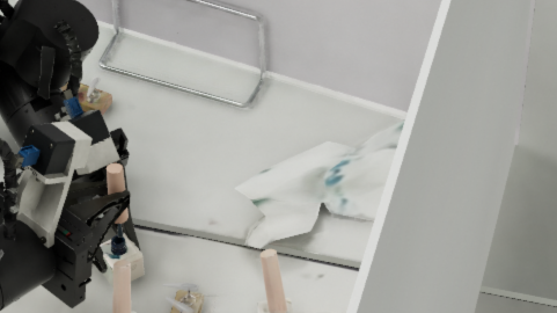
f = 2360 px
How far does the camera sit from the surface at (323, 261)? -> 2.01 metres
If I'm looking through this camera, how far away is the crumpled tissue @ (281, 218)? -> 2.00 metres
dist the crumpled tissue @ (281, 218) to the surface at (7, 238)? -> 0.28 metres
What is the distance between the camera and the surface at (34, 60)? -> 1.96 metres
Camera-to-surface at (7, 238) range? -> 1.82 metres
